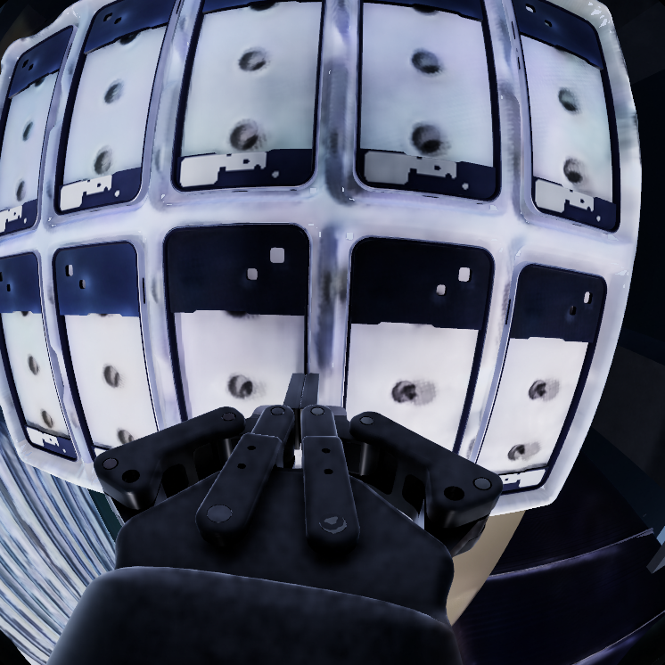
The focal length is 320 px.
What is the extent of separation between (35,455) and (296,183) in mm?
311

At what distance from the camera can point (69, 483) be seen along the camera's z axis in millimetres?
243

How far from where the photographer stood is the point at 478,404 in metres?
0.17

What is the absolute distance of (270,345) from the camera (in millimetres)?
167

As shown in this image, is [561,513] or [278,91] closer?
[278,91]

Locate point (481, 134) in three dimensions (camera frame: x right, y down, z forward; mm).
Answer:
(78, -104, 134)

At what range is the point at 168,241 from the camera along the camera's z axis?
14.1 centimetres

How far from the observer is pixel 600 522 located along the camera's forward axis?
0.40 metres

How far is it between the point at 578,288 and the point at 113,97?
0.30 meters

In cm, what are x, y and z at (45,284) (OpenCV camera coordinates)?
(-18.7, -3.1, 14.8)

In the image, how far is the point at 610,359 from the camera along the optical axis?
0.15 metres

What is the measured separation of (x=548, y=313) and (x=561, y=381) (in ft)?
0.18

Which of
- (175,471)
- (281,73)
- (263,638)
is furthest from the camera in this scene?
(281,73)

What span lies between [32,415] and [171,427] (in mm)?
223

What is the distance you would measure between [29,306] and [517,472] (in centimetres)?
36.8

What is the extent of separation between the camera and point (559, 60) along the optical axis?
114mm

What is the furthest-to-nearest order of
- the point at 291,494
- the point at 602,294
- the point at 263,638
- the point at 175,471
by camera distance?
the point at 602,294 → the point at 175,471 → the point at 291,494 → the point at 263,638

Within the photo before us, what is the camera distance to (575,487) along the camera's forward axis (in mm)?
521

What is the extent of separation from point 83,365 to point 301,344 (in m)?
0.15

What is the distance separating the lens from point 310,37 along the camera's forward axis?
4.75 inches

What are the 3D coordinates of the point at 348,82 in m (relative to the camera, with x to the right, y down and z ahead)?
(0.008, -0.125, 0.127)

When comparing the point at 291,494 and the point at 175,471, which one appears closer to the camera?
the point at 291,494

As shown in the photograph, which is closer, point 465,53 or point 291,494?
point 291,494
